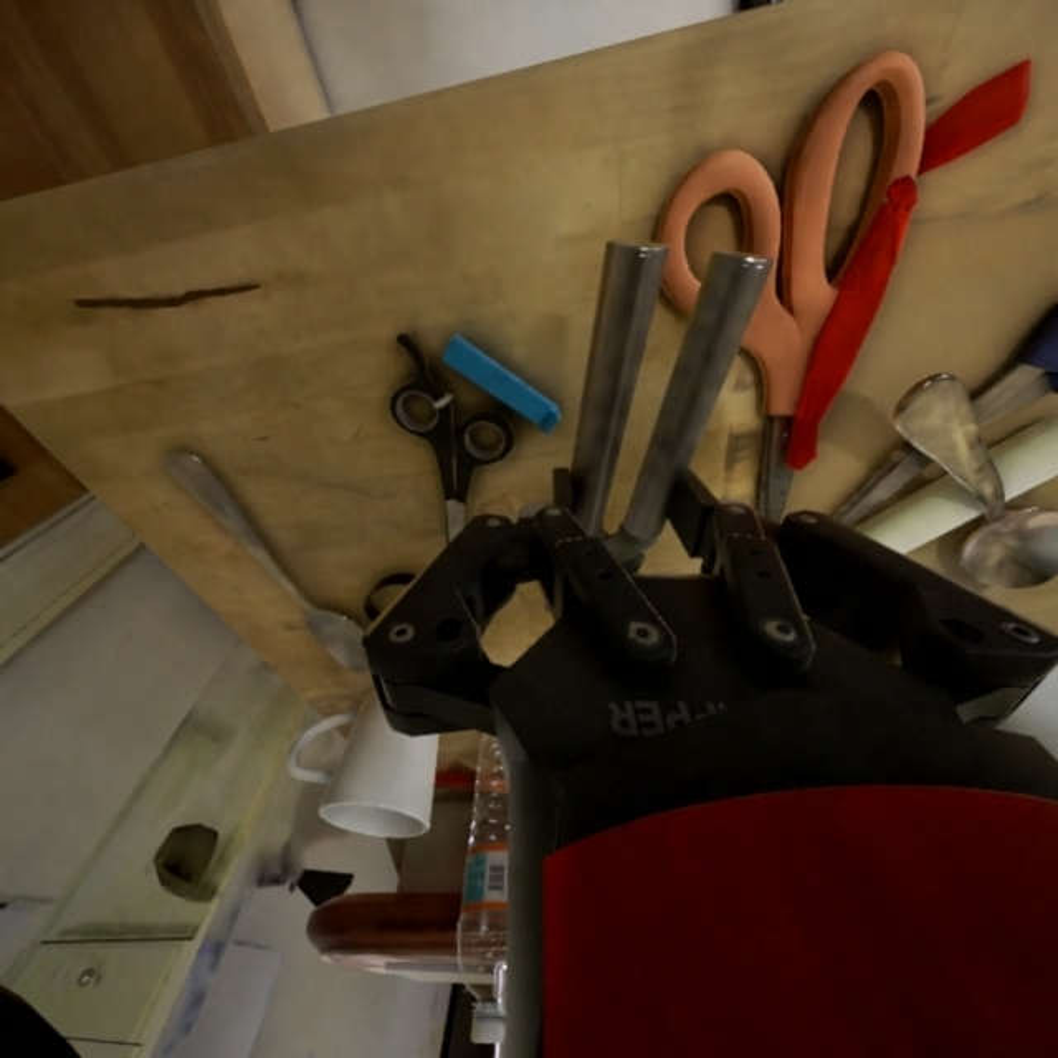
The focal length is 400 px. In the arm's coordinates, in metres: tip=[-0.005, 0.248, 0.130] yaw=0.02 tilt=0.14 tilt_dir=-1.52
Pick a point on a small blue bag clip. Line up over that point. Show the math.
Small blue bag clip: pixel (513, 386)
Going straight down, the gripper lands at: (601, 435)
Gap right in the image ≈ -0.044 m
Gap up in the image ≈ 0.031 m
Image right, in the arm's axes = (cos(yaw), sin(yaw)) = (cos(0.02), sin(0.02)) = (1.000, 0.020)
Image up, in the arm's axes = (-sin(yaw), cos(yaw)) = (-0.020, 1.000)
Move = gap right · image right + gap up · image up = -0.044 · (1.000, 0.020) + 0.031 · (-0.020, 1.000) = (-0.045, 0.030) m
New position = tip + move = (-0.005, 0.248) + (-0.045, 0.030) = (-0.050, 0.278) m
Distance to move = √((-0.045)² + 0.030²) = 0.054 m
Lined up before moving (within 0.02 m)? 0.054 ≥ 0.02, so no
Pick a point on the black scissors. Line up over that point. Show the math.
Black scissors: pixel (452, 480)
Going straight down, the gripper lands at: (601, 435)
Gap right in the image ≈ -0.080 m
Gap up in the image ≈ -0.020 m
Image right, in the arm's axes = (cos(yaw), sin(yaw)) = (cos(0.02), sin(0.02)) = (1.000, 0.020)
Image up, in the arm's axes = (-sin(yaw), cos(yaw)) = (-0.020, 1.000)
Move = gap right · image right + gap up · image up = -0.080 · (1.000, 0.020) + (-0.020) · (-0.020, 1.000) = (-0.080, -0.022) m
New position = tip + move = (-0.005, 0.248) + (-0.080, -0.022) = (-0.085, 0.226) m
Distance to move = √((-0.080)² + (-0.022)²) = 0.083 m
Lined up before moving (within 0.02 m)? 0.083 ≥ 0.02, so no
